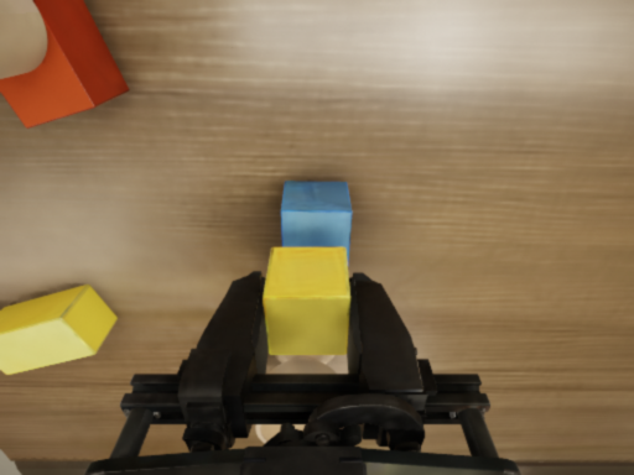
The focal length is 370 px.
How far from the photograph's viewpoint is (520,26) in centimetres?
14.1

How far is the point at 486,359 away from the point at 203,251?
0.196 meters

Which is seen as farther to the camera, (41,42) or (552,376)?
(552,376)

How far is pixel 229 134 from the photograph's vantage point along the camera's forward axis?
0.164 metres

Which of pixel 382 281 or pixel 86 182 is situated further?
pixel 382 281

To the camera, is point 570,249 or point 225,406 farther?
point 570,249

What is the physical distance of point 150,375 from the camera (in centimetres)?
10.7

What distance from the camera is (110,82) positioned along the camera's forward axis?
0.141 meters

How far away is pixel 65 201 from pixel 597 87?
0.813 ft

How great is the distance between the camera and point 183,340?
0.236 m

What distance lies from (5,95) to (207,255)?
0.105 meters

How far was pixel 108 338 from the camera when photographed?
0.235 meters

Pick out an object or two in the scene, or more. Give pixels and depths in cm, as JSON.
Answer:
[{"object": "yellow cube", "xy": [312, 304], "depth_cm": 12.1}, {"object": "long yellow block", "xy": [45, 343], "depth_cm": 19.7}, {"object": "red block", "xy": [50, 89], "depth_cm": 12.6}]

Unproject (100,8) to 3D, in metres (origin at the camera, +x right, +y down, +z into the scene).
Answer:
(-0.081, -0.086, 0.138)

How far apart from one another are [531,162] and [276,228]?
0.126 meters

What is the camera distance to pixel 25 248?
0.197m

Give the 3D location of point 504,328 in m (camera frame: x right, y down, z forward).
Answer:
(0.118, 0.057, 0.230)

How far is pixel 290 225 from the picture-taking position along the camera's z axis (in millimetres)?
154
